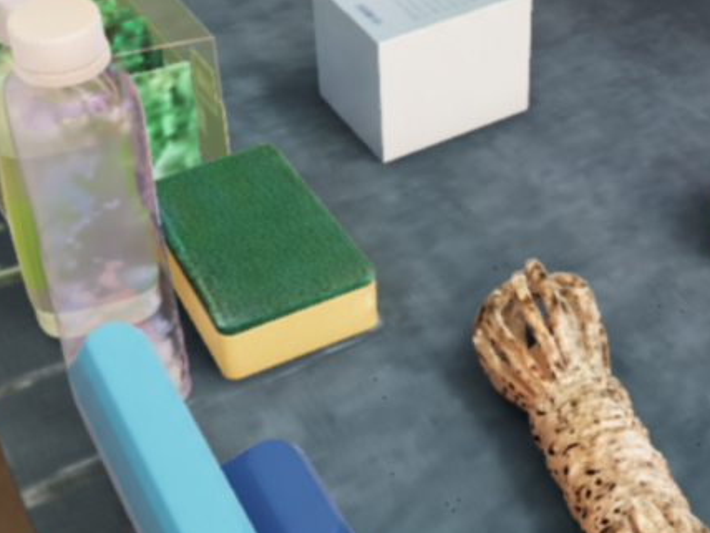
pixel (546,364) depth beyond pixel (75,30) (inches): 3.0
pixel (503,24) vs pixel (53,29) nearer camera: pixel (53,29)
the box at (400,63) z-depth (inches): 26.9
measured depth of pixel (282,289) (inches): 23.8
